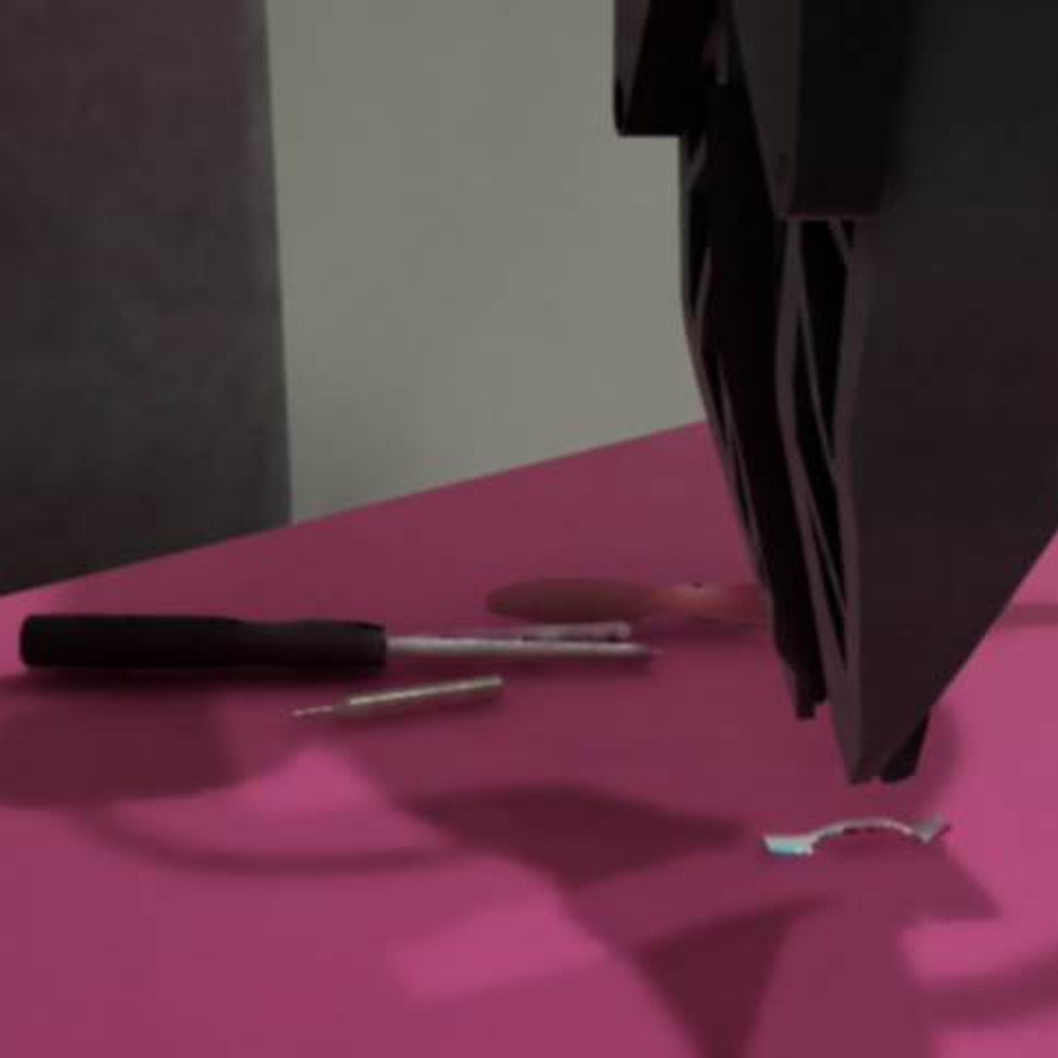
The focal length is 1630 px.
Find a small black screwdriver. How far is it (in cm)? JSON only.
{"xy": [137, 644], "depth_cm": 21.3}
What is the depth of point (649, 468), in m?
0.311
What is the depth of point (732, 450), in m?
0.179
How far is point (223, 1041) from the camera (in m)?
0.144
